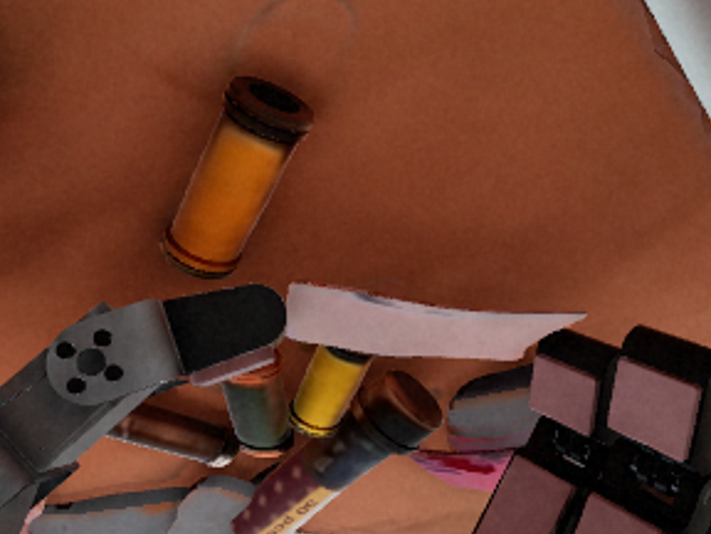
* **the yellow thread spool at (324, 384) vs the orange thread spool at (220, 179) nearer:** the orange thread spool
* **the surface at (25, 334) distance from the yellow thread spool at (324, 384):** 9.6 centimeters
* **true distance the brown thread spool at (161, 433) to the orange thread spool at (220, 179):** 12.1 centimeters
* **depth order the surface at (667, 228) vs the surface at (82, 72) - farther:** the surface at (667, 228)
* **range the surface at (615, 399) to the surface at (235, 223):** 11.2 centimeters
